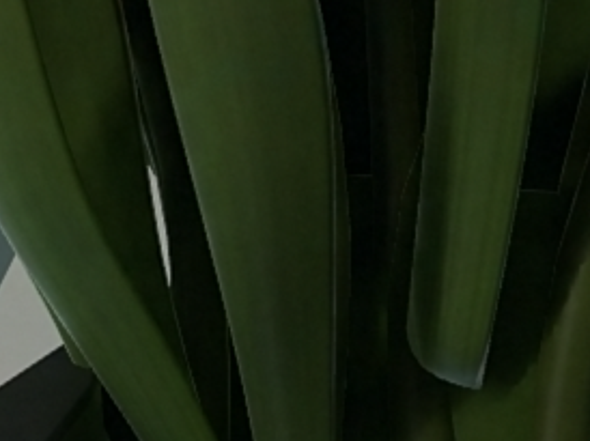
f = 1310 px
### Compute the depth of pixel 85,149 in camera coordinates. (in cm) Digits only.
9.6

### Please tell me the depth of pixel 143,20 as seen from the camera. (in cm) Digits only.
9.9

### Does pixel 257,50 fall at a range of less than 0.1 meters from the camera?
yes

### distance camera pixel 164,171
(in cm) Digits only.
10.1

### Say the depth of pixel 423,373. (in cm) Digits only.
9.3

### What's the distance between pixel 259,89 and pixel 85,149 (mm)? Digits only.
31

